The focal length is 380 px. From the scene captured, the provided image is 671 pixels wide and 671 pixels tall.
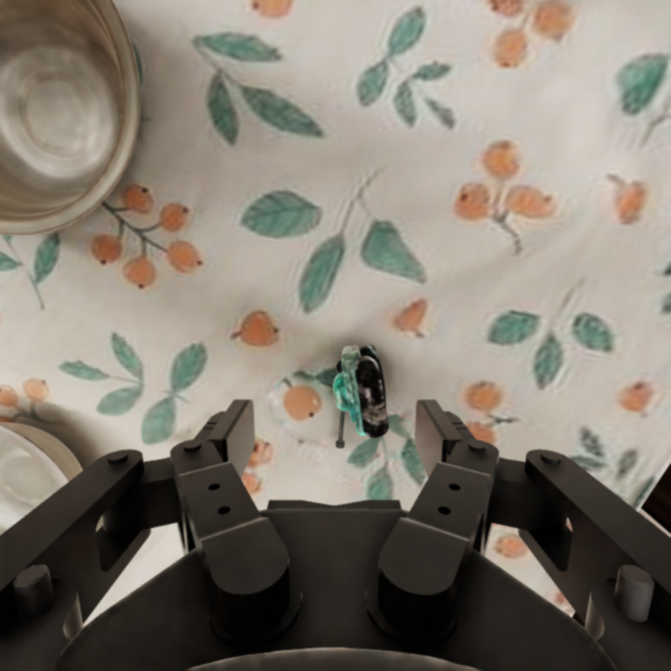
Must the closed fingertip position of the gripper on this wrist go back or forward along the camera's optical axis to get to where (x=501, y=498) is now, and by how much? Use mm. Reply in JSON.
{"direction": "back", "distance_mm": 51}

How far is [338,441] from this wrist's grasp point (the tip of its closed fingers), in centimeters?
9.3

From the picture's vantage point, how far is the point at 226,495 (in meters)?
0.081

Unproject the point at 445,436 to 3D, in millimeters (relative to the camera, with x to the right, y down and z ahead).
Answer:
(35, 32, 121)

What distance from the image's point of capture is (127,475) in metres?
0.099

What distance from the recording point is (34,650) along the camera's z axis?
0.062 m

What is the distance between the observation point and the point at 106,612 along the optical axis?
0.063 m

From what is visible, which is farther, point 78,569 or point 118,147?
point 118,147

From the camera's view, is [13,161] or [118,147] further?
[13,161]

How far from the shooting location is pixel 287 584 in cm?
6.1

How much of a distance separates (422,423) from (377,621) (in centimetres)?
9.1

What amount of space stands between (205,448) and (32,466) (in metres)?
0.238

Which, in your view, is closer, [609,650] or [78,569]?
[609,650]

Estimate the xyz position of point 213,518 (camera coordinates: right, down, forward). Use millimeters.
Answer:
(-24, 36, 74)

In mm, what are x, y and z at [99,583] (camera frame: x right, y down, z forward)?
(-55, 57, 89)

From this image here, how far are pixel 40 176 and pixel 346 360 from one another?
20.8cm

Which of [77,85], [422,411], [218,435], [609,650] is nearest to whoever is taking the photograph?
[609,650]

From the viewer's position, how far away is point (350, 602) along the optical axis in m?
0.063

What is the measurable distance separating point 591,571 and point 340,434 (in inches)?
6.65

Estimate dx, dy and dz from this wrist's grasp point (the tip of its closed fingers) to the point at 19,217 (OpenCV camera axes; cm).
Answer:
(-15.5, -9.3, 3.2)

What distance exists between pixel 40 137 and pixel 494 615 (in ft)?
0.971

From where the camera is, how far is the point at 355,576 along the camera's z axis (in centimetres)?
6.8

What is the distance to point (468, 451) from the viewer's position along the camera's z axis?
11.0 centimetres

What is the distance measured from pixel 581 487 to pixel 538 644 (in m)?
0.047

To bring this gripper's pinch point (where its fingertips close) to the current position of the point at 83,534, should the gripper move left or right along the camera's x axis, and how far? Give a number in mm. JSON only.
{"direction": "left", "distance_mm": 55}

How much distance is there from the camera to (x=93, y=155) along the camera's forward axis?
22.2 centimetres

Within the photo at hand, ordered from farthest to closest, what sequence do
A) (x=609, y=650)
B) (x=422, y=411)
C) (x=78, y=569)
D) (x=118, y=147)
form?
(x=118, y=147), (x=422, y=411), (x=78, y=569), (x=609, y=650)
